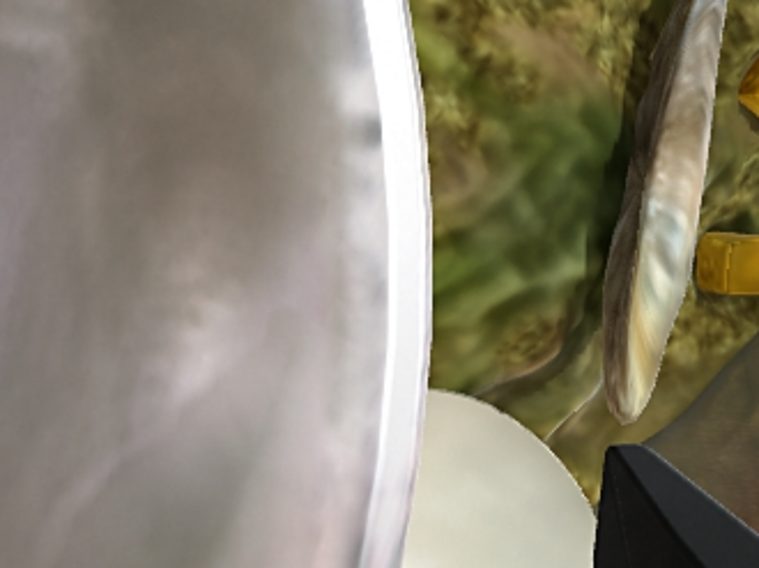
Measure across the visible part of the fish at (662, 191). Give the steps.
Physical size ≈ 2.0 cm
Edges: (625, 184), (701, 199)
Size in the image = sqrt((701 - 625)^2 + (199 - 184)^2) = 77 px
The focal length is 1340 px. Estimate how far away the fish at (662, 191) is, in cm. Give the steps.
Distance from the camera = focal length * physical size / size in the image = 1340 * 2.0 / 77 = 34.8 cm
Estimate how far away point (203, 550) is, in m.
0.160
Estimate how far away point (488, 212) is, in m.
0.361
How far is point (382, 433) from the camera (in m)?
0.139
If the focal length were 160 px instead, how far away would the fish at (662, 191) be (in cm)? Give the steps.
Distance from the camera = focal length * physical size / size in the image = 160 * 2.0 / 77 = 4.2 cm
